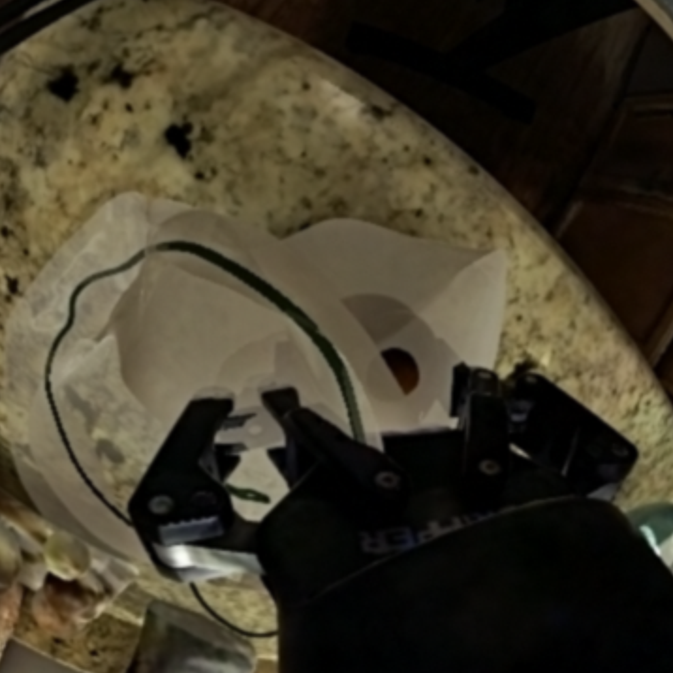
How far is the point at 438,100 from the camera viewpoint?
2.987 ft

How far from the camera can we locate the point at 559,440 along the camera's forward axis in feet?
0.363

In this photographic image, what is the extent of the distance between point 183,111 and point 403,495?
0.563 ft

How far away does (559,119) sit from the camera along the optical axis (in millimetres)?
949

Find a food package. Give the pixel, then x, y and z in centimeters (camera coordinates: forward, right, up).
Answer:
(15, 591), at (24.5, -39.3, -33.1)

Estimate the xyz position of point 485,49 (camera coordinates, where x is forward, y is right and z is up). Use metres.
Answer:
(0.564, 0.334, 0.610)

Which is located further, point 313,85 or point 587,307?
point 587,307

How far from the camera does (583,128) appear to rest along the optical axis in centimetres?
96.5

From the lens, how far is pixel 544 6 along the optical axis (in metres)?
0.334

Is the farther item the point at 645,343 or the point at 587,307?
the point at 645,343

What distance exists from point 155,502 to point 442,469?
6.9cm

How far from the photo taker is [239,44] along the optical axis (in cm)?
12.3

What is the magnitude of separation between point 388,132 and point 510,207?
0.076 metres

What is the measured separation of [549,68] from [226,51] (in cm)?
135.4

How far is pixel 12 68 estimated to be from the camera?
10.1 cm

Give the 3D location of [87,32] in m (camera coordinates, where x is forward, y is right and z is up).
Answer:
(0.105, -0.124, 0.152)

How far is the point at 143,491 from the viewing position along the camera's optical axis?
0.227ft

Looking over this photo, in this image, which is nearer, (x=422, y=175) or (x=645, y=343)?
(x=422, y=175)
